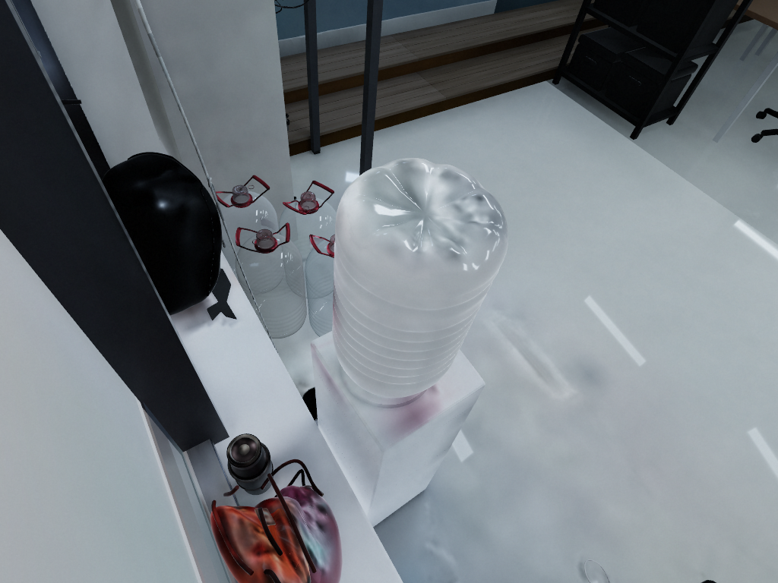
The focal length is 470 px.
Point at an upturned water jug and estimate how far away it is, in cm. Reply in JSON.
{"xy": [432, 243], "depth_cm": 60.4}
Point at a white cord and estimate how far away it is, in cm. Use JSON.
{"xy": [151, 36], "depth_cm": 127.5}
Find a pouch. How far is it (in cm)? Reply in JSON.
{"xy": [239, 531], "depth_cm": 90.4}
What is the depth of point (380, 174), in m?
0.668
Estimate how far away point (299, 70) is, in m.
2.975
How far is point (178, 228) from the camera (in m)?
1.365
